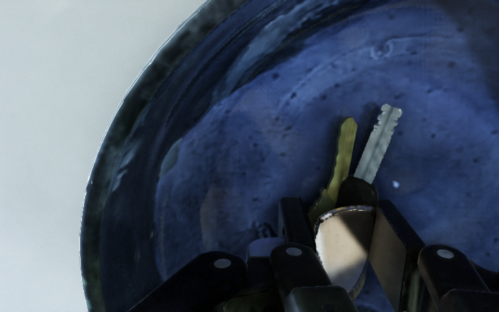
> If I want the jaws centered on the point at column 11, row 239 vertically in the wrist view, how far up or down do I go? Measure in millimeters.
Down: 21 mm.
> The gripper needs to line up with the point at column 41, row 212; what side-to-side move does that take? Measure in millimeters.
Left: 115 mm.
> If the end effector travels 56 mm straight along where it's pointed, does it stop short of the point at column 41, row 212?
No.
